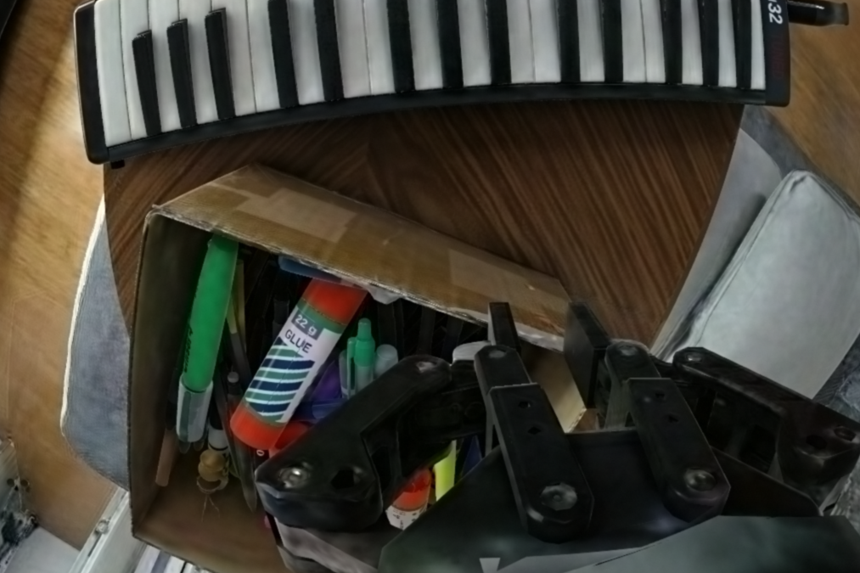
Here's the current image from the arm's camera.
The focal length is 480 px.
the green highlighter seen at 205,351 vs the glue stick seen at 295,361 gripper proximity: The glue stick
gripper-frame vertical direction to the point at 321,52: Up
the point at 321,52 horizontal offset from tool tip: Left: 9.0 cm
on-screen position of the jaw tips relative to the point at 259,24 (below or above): Below
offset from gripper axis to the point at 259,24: Left: 12.2 cm / up: 12.4 cm
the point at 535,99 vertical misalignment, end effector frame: Up: 8.4 cm
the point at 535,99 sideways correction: Right: 0.9 cm
